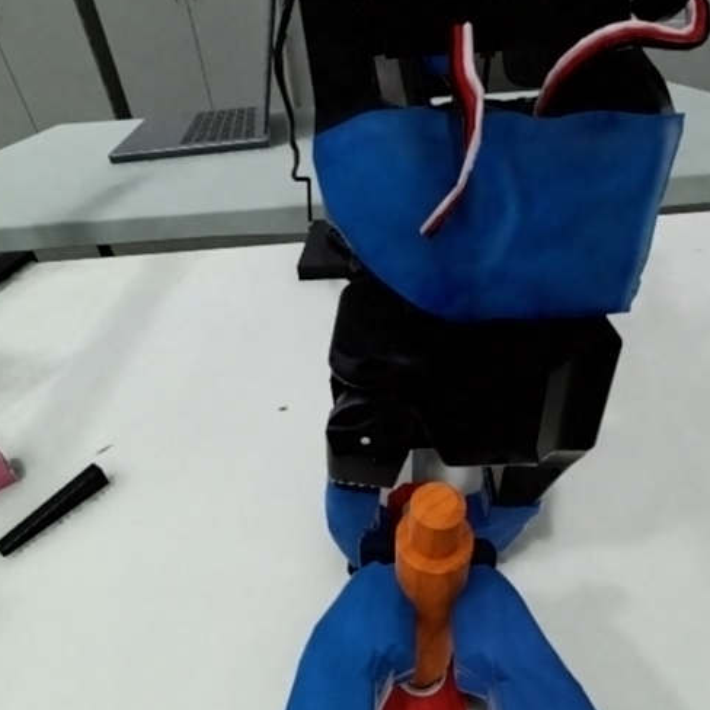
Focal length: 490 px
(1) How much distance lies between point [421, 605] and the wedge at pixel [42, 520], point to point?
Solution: Approx. 173 mm.
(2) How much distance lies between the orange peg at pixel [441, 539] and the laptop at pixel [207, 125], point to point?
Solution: Approx. 885 mm.
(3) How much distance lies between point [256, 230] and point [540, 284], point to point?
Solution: Approx. 477 mm.
